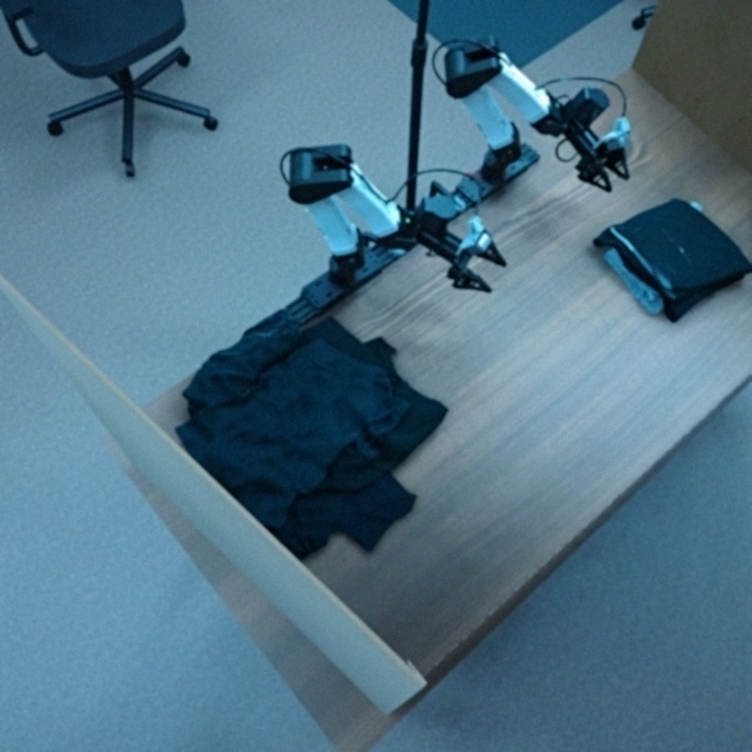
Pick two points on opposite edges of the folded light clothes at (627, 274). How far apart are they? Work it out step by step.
Real size ~ 19.7 cm
Endpoints: (606, 253), (661, 310)
Apparent size = sqrt((661 - 606)**2 + (310 - 253)**2) = 79 px
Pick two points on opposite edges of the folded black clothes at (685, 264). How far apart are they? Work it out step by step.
Real size ~ 26.9 cm
Endpoints: (635, 215), (714, 293)
Apparent size = sqrt((714 - 635)**2 + (293 - 215)**2) = 111 px
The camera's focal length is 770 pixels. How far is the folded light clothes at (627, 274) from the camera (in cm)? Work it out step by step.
Depth = focal length * real size / apparent size = 770 * 19.7 / 79 = 192.0 cm
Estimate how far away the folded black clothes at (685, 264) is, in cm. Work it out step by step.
Depth = focal length * real size / apparent size = 770 * 26.9 / 111 = 186.6 cm
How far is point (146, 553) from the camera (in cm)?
228.3
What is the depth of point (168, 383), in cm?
252.6
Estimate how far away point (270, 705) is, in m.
2.116
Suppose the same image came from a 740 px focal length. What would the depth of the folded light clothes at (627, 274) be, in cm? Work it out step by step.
Depth = focal length * real size / apparent size = 740 * 19.7 / 79 = 184.5 cm
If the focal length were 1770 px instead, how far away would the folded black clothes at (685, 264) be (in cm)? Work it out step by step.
Depth = focal length * real size / apparent size = 1770 * 26.9 / 111 = 428.9 cm
